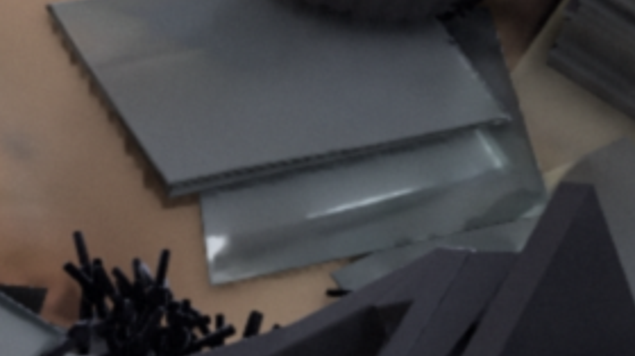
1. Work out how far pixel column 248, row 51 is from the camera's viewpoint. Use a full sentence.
Pixel column 248, row 51 appears at a camera distance of 63.1 cm.
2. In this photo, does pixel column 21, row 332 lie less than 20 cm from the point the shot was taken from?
No.
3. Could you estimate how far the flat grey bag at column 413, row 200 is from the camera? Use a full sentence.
The distance from the camera to the flat grey bag at column 413, row 200 is 59.1 cm.
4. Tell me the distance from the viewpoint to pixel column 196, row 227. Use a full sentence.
Seen from the camera, pixel column 196, row 227 lies at a depth of 57.5 cm.
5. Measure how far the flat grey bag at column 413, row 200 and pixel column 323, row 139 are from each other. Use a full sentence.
The 3D distance between the flat grey bag at column 413, row 200 and pixel column 323, row 139 comes to 5.4 cm.
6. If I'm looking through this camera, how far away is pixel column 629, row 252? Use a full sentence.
In camera coordinates, pixel column 629, row 252 has a depth of 58.7 cm.
